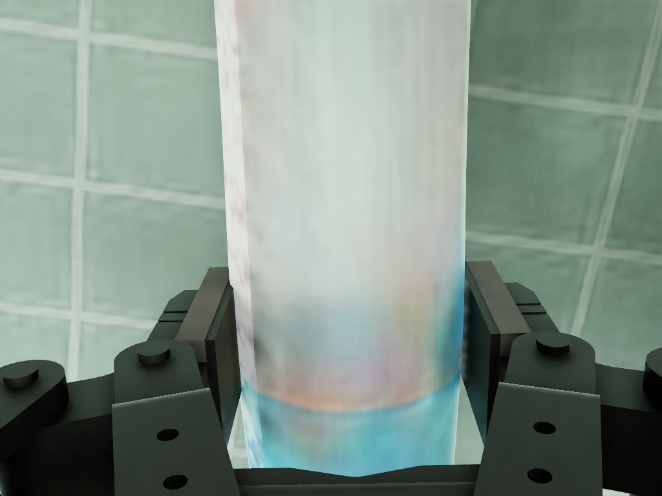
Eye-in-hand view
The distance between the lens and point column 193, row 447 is 8.2 cm.
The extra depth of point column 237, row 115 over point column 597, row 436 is 4.2 cm.
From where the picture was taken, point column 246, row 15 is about 11.6 cm away.
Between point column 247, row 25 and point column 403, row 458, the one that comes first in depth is point column 247, row 25.
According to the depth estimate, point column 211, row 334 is 12.3 cm from the camera.
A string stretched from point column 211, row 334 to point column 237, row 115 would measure 3.6 cm.
